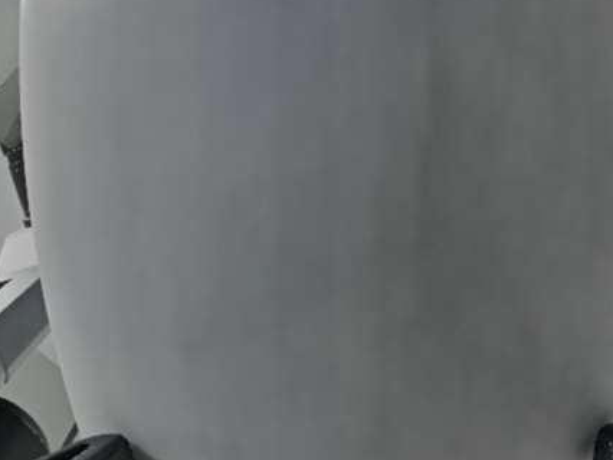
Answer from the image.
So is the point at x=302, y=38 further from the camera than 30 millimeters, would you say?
Yes.
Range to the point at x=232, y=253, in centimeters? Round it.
7 centimeters.
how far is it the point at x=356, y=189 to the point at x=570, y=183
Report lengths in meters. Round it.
0.03 meters.
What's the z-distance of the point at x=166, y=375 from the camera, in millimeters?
80 millimeters.
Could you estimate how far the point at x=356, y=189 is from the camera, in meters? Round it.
0.06 meters.
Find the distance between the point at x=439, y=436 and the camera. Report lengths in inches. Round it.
3 inches.
